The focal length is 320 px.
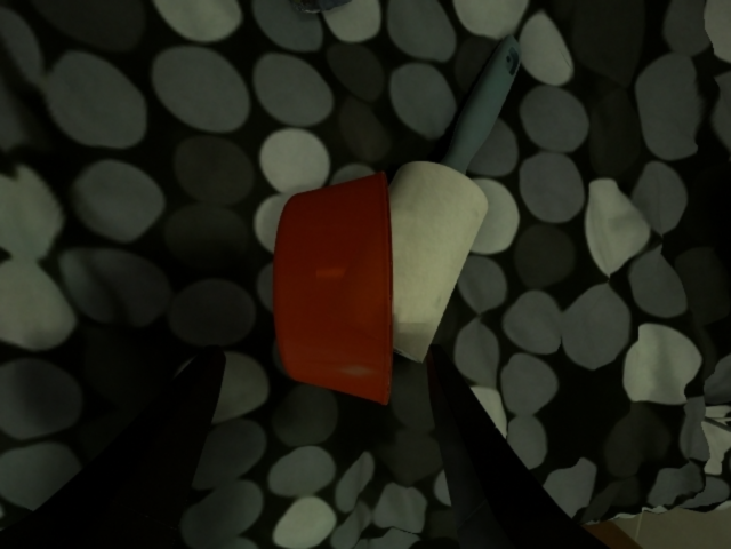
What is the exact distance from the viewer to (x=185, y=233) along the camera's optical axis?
0.166m

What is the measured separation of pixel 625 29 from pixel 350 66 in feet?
0.739

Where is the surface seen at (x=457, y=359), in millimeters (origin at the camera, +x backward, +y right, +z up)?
(-232, 67, -62)

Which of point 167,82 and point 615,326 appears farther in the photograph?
point 615,326

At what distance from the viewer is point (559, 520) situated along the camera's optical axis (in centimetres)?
6.9

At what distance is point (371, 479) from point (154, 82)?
0.945 feet

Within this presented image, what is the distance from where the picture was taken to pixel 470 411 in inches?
3.65

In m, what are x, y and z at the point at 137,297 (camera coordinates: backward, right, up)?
(-0.154, -0.111, -0.011)

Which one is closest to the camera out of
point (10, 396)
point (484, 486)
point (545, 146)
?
point (484, 486)

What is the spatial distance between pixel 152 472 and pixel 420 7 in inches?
11.00

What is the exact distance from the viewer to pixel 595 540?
0.209 feet

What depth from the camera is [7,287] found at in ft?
0.488

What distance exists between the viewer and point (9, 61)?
0.142 meters

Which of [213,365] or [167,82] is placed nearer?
[213,365]

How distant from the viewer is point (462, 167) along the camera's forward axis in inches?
7.82

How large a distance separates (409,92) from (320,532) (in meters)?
0.305

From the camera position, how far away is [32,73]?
148mm
